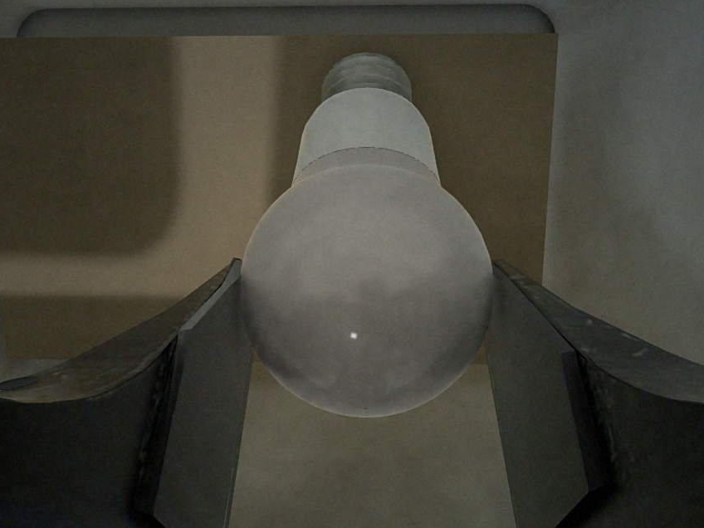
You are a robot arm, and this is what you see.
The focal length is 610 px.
Input: For this image, determine the depth of the surface at [372, 1]. Answer in m.
Output: Approximately 0.253 m
Input: how far away is the surface at [694, 249] from the camera in this shot
Answer in m.
Output: Approximately 0.159 m
Input: From the camera, how far is the white light bulb near [400, 287], in m?
Output: Approximately 0.112 m
Input: what depth is the surface at [678, 409] at
Answer in m.
Output: Approximately 0.062 m
